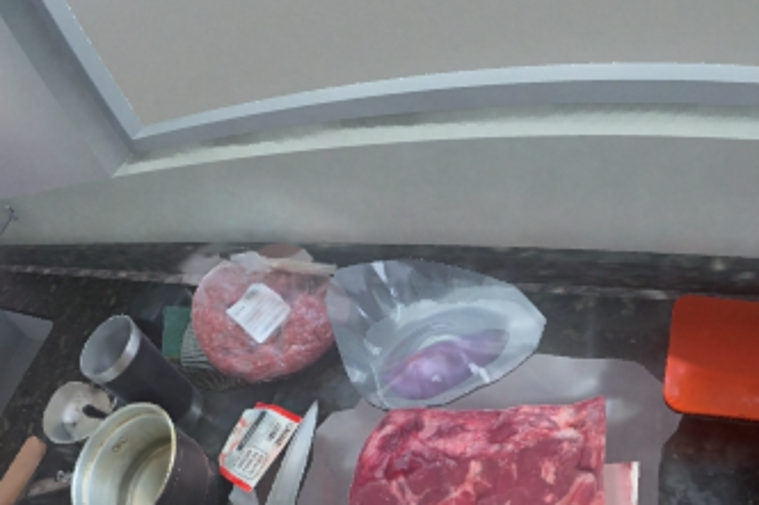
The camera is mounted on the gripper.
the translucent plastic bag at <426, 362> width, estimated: 0.243 m
